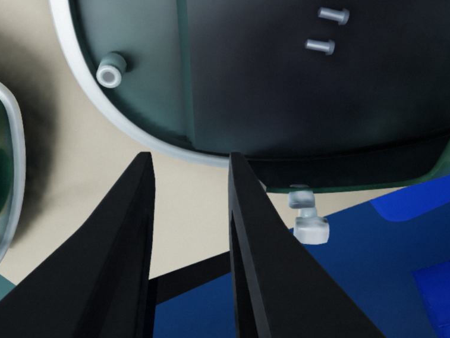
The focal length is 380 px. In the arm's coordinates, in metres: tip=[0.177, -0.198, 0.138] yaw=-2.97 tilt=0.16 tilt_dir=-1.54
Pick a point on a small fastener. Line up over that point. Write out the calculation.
Small fastener: at (335, 15)
Spot straight below the gripper: (192, 78)
Gap right in the picture ≈ 0.050 m
Gap up in the picture ≈ 0.025 m
Picture right, in the arm's axes = (cos(yaw), sin(yaw)) = (cos(-2.97), sin(-2.97)) = (-0.985, -0.171)
Picture up, in the arm's axes = (-sin(yaw), cos(yaw)) = (0.171, -0.985)
Move = gap right × picture right + gap up × picture up = 0.050 × (-0.985, -0.171) + 0.025 × (0.171, -0.985) = (-0.045, -0.033) m
Target = tip + move = (0.177, -0.198) + (-0.045, -0.033) = (0.132, -0.231) m
Length of the move = √((-0.045)² + (-0.033)²) = 0.056 m
Already lined up (within 0.02 m)? 0.056 ≥ 0.02, so no
